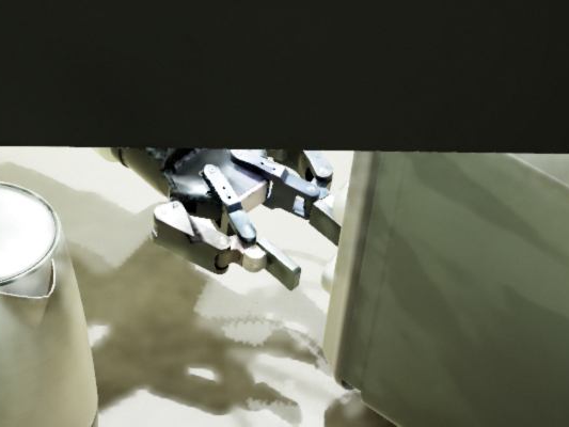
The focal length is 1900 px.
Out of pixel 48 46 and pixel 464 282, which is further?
pixel 464 282

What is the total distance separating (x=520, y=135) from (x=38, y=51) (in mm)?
201

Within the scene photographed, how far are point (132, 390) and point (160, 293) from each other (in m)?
0.10

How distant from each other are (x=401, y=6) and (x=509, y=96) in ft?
0.21

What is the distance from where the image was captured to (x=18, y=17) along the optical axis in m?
0.75

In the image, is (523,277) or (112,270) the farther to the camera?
(112,270)

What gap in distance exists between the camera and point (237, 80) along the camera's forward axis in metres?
0.77

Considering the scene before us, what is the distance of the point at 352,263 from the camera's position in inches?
46.52

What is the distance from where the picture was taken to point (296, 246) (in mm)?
1417

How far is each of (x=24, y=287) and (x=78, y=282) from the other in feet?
0.96

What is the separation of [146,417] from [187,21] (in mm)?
565

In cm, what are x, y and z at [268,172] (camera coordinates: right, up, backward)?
(-1.1, 2.8, -130.5)

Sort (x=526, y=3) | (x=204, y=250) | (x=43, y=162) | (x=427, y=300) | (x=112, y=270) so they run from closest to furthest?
(x=526, y=3), (x=427, y=300), (x=204, y=250), (x=112, y=270), (x=43, y=162)

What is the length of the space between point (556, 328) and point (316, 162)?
29.4 centimetres

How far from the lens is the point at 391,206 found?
44.53 inches

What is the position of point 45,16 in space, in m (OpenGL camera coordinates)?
(-0.094, 0.078, -0.746)

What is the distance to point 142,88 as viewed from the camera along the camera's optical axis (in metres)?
0.77

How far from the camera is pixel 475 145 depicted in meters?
0.79

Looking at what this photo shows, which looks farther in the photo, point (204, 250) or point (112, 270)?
point (112, 270)

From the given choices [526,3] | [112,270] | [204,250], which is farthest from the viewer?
[112,270]

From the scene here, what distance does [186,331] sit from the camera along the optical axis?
1.34 meters

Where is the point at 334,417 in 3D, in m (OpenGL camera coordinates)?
(0.034, -0.138, -1.277)

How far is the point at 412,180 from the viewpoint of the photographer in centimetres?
110.8
